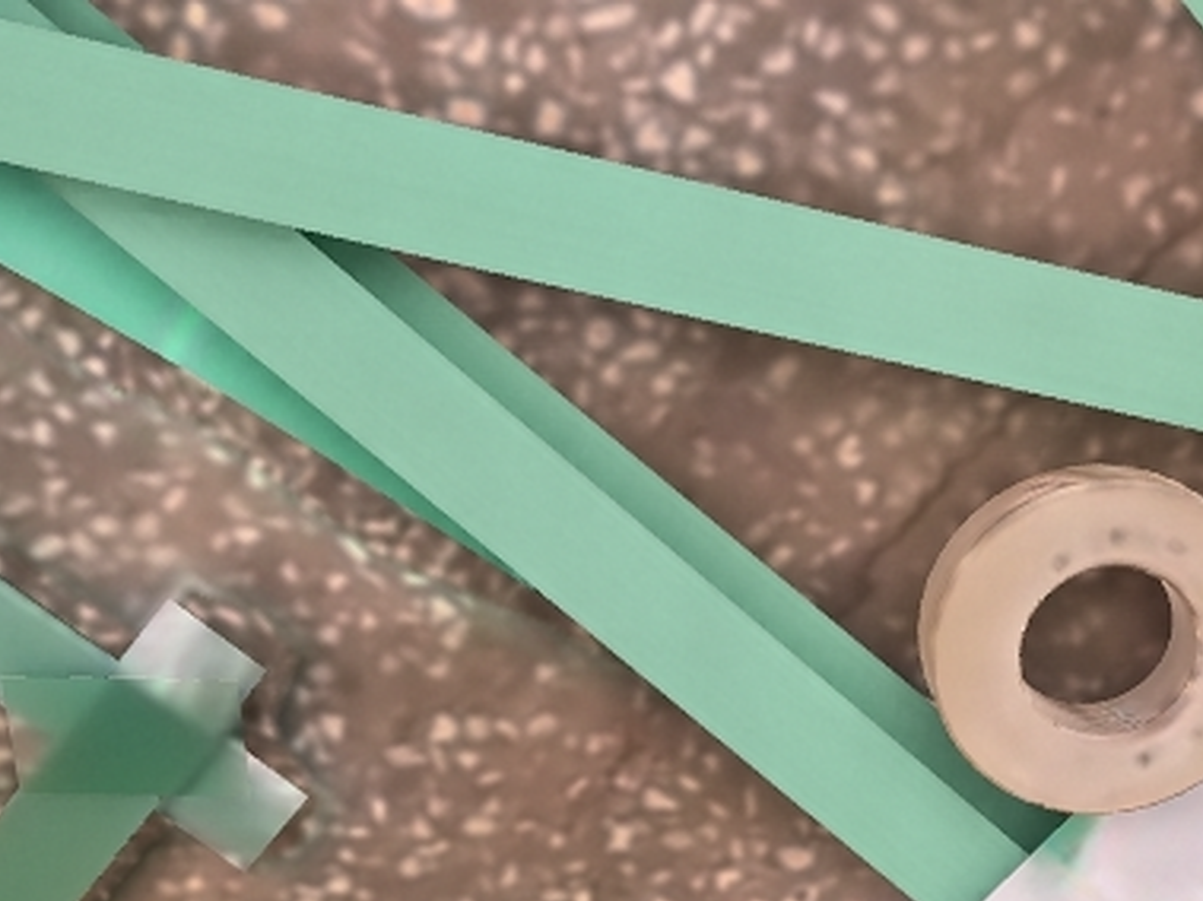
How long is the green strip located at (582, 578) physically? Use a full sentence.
The physical length of the green strip located at (582, 578) comes to roughly 136 mm.
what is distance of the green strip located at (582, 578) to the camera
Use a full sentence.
The green strip located at (582, 578) is at a depth of 197 mm.
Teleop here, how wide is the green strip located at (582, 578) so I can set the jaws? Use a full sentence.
The width across the green strip located at (582, 578) works out to 15 mm.
